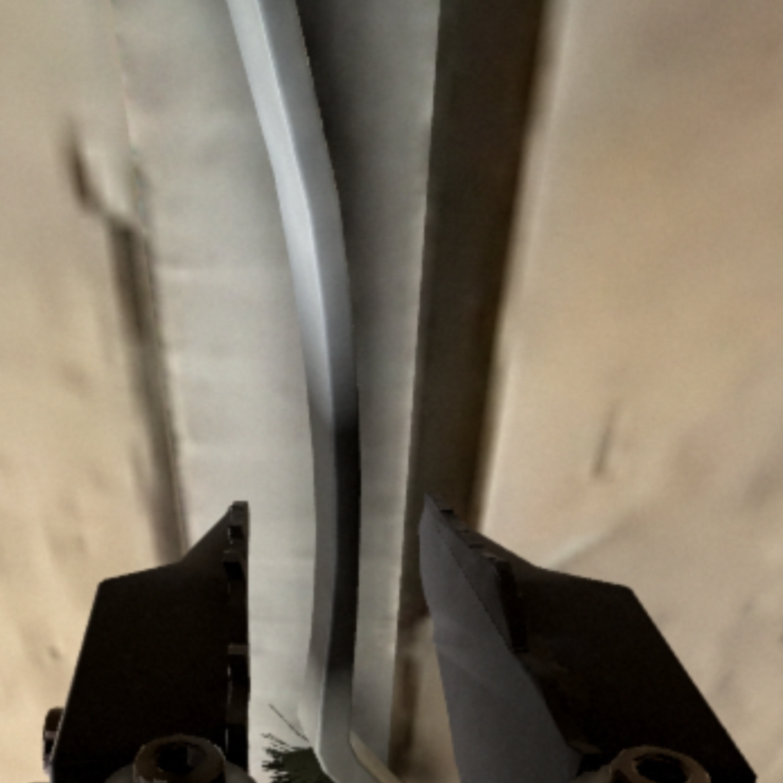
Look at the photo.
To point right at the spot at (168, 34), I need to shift 1.9 centimetres left and 5.2 centimetres up.
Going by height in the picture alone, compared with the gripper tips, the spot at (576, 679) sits lower.
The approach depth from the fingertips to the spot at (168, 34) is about 1.3 centimetres.
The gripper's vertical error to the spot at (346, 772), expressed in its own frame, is 7.1 centimetres down.
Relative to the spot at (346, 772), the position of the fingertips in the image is higher.
